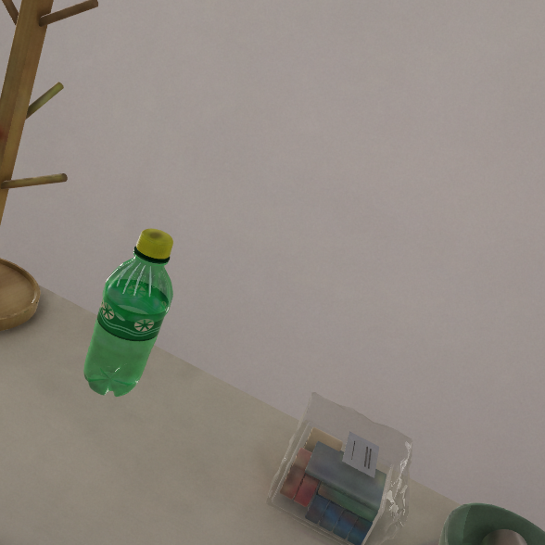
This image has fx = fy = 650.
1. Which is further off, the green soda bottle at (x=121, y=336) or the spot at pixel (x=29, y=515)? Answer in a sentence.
The farther one is the green soda bottle at (x=121, y=336).
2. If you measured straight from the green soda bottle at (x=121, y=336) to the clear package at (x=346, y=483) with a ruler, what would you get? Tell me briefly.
Straight line: 9.1 inches.
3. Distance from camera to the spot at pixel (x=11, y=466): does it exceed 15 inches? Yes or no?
yes
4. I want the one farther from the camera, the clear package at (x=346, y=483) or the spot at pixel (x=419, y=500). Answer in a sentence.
The spot at pixel (x=419, y=500) is more distant.
